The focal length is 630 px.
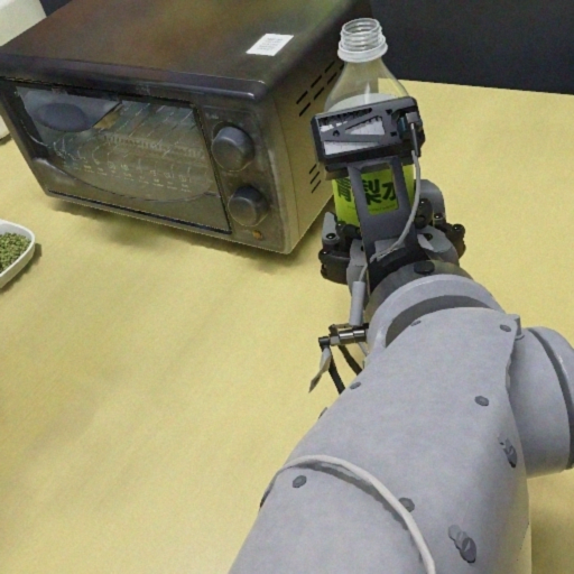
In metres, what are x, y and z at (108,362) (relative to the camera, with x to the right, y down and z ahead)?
(-0.169, 0.072, 0.593)

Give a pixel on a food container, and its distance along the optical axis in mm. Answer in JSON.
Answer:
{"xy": [3, 223], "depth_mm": 753}

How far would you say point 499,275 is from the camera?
23.34 inches

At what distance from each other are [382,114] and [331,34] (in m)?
0.249

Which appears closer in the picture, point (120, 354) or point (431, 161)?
point (120, 354)

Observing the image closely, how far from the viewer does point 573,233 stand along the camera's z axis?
0.617 metres

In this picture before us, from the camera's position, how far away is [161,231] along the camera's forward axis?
0.726m

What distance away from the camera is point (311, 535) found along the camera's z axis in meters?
0.189

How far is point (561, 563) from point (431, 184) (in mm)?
281

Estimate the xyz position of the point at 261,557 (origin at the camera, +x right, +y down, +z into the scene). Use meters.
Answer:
(-0.008, 0.082, 0.190)

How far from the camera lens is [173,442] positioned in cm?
51.7

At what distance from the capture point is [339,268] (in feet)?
1.500

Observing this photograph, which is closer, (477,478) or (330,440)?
(477,478)

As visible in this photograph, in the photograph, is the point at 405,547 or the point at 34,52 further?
the point at 34,52

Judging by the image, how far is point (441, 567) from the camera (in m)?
0.180

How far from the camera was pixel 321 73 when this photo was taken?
0.590 metres

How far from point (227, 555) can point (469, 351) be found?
267 mm

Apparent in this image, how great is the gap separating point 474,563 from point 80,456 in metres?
0.408
